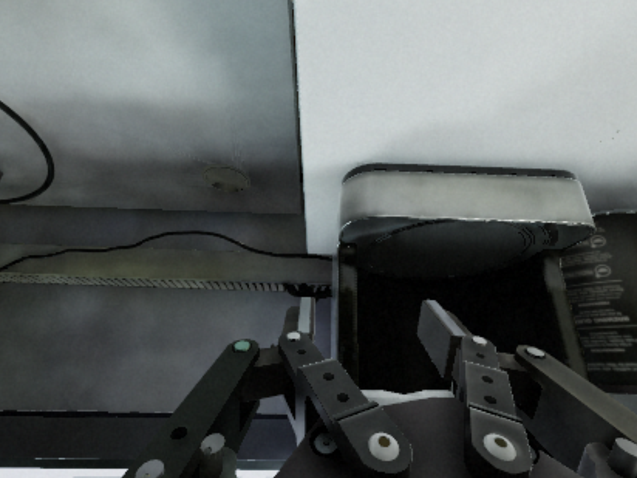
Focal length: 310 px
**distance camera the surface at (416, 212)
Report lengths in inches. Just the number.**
8.6

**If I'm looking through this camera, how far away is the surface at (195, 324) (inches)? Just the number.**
20.9

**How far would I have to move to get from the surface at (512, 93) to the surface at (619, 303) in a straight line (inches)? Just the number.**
8.8

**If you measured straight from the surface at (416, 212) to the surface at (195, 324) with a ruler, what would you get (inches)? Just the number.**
17.9

